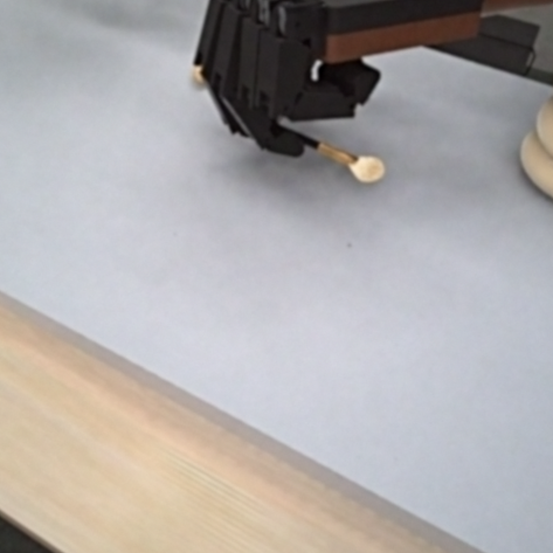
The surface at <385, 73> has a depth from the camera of 0.613 m.
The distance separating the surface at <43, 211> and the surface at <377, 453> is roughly 0.293 m.
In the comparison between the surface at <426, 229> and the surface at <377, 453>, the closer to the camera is the surface at <377, 453>.
